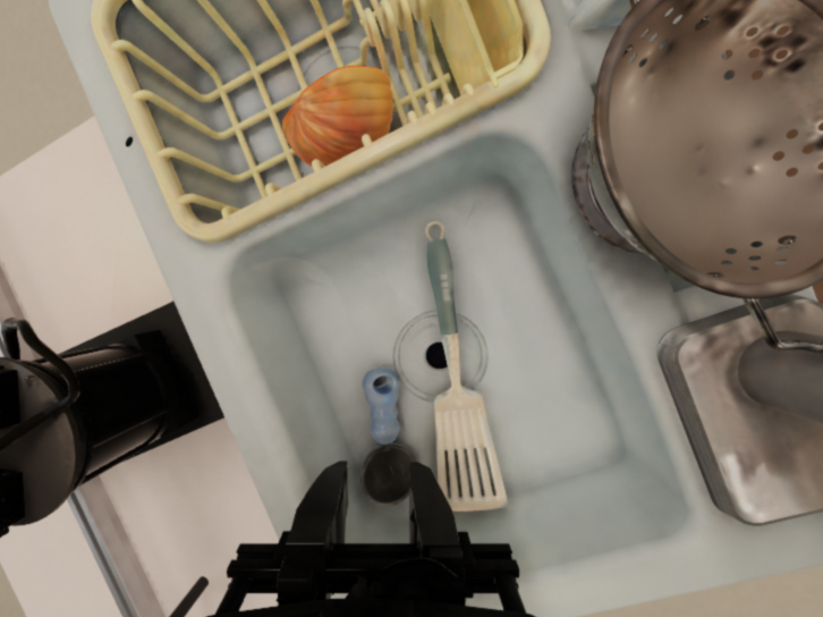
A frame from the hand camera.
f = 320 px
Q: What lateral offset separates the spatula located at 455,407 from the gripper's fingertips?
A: 48 millimetres to the right.
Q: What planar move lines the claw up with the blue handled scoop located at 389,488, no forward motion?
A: 4 millimetres to the right, 43 millimetres down.
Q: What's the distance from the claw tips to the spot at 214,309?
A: 121 millimetres.
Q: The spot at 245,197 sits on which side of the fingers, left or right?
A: Left.
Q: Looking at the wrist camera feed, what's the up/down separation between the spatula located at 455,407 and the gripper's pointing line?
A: 12 millimetres up.
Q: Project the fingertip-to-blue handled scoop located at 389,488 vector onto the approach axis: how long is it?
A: 52 millimetres.
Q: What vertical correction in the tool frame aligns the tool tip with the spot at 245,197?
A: 150 millimetres up.
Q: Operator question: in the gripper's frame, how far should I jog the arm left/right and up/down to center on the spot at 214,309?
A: 85 millimetres to the left, 84 millimetres up.
